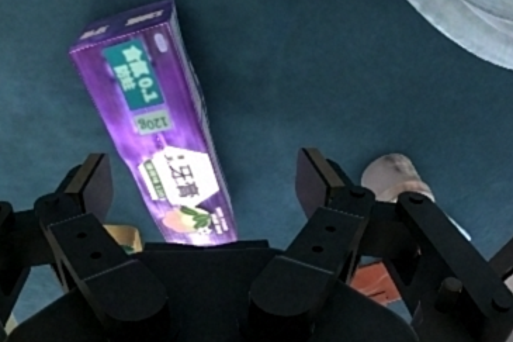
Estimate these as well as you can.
Give the vertical distance between the gripper's pointing direction and the purple toothpaste box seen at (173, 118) in the hand-mounted camera view. Give it in centimeters.
Estimate: 0.3 centimeters up.

Give the vertical distance between the gripper's pointing direction and the small off-white jar seen at (384, 169) in the hand-mounted camera view. Give it in centimeters.
Estimate: 5.3 centimeters down.

Give the vertical distance between the gripper's pointing direction and pixel (443, 204) in the hand-mounted camera view. Give it in centimeters.
Estimate: 11.5 centimeters down.

Guess how far the small off-white jar seen at (384, 169) is from the lens. Give it in centimeters.
The camera is 27.6 centimeters from the small off-white jar seen at (384, 169).

Is the purple toothpaste box leftward or rightward of the gripper?
Confirmed: left.

Left of the end effector or right of it, where's the small off-white jar seen at (384, 169)?
Should be right.

